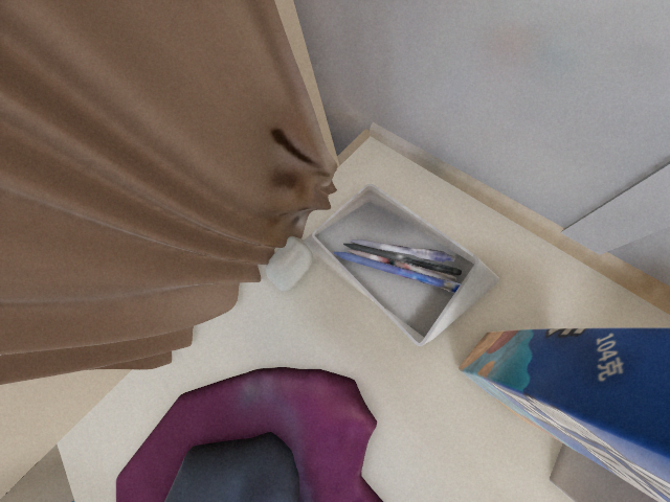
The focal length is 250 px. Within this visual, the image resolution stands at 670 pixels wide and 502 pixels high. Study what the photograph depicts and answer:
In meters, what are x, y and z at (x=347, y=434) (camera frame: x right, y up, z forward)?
(0.013, -0.193, 0.261)

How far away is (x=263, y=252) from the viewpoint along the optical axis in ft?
1.12

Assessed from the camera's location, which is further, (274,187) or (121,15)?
(274,187)

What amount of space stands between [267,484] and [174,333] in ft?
0.70

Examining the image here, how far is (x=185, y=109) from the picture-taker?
0.17m

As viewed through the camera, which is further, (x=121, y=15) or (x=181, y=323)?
(x=181, y=323)

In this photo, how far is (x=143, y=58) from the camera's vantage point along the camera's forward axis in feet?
0.47

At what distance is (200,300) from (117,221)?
0.17m

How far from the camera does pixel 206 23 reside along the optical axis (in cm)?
15.7

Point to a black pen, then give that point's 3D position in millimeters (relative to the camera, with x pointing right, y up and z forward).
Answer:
(428,264), at (118, -16, 313)

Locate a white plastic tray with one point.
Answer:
[404,305]

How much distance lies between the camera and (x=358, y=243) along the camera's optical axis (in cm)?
34.5

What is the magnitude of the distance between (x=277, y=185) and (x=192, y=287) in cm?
16.8

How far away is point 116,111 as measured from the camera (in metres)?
0.15

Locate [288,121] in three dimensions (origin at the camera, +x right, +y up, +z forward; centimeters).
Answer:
(-4.2, 11.6, 22.3)

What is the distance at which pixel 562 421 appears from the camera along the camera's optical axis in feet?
0.42

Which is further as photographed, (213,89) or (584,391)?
(213,89)

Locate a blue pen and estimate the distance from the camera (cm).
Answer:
[355,258], 33.5 cm

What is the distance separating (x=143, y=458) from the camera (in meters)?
0.31

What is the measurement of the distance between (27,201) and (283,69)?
19.2 centimetres
